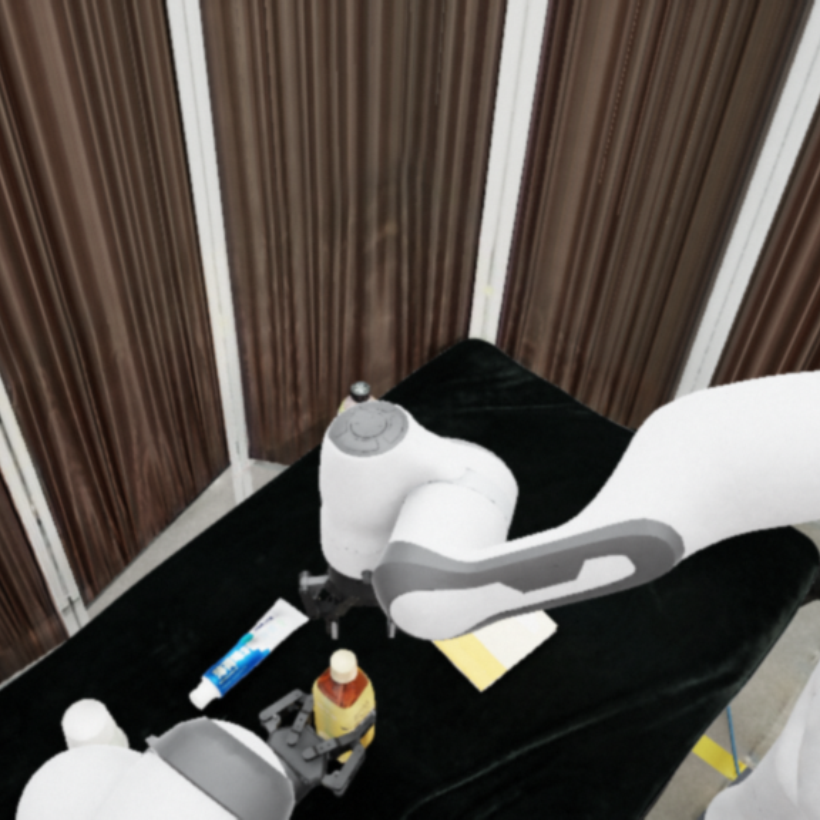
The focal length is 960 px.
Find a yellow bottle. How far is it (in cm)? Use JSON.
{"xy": [340, 713], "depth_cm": 111.0}
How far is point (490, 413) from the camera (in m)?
1.641
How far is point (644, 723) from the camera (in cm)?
125.9
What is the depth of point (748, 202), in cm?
167.0
